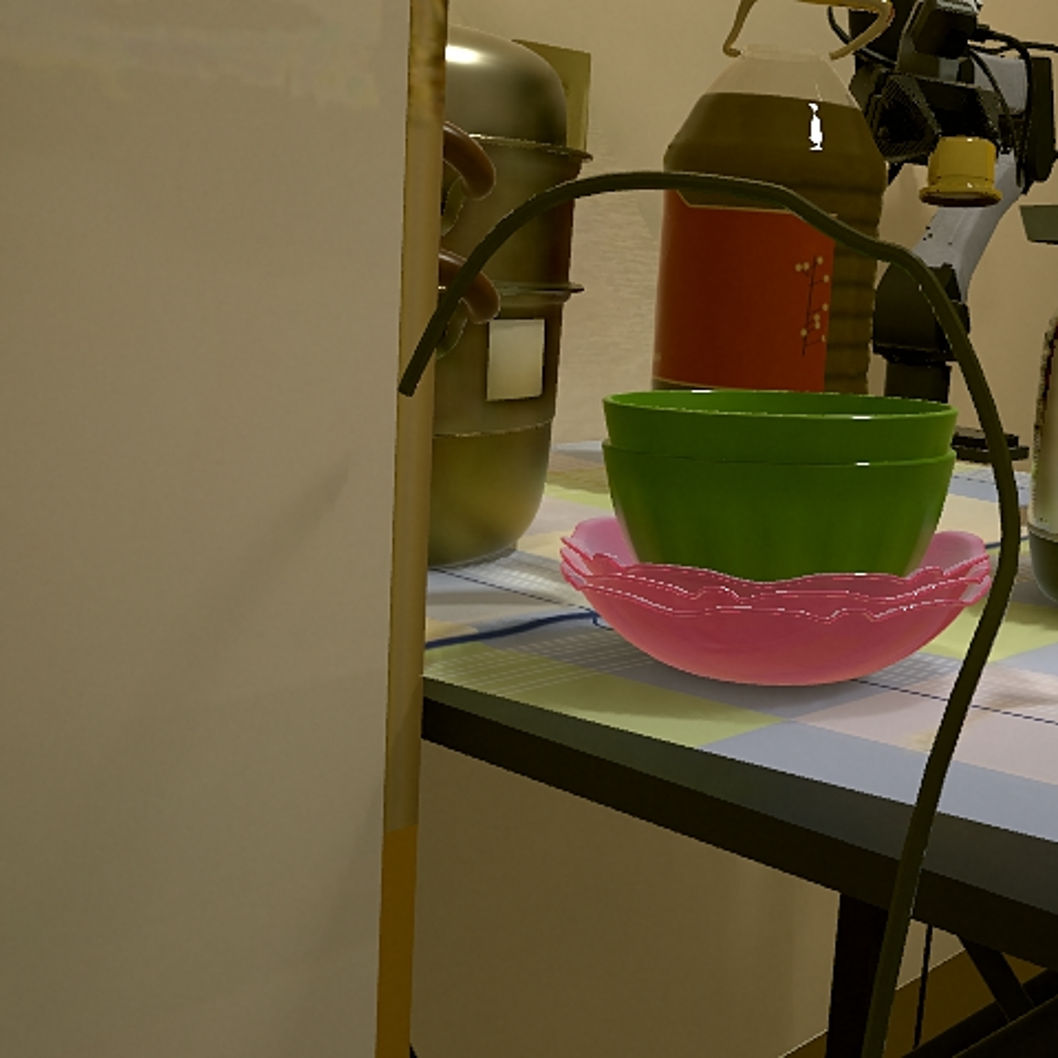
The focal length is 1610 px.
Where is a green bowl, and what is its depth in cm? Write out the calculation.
Position in the image: (913, 430)
Opposite edges: (606, 426), (954, 426)
Span in pixels = 954 - 606 = 348 px
Actual span ≈ 14.0 cm
Depth = focal length * actual span / span in pixels = 1610 * 14.0 / 348 = 64.8 cm
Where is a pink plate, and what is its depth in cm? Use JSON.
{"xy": [860, 633], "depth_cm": 61.5}
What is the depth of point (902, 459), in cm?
62.6
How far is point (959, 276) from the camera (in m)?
1.511
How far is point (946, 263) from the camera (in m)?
1.510
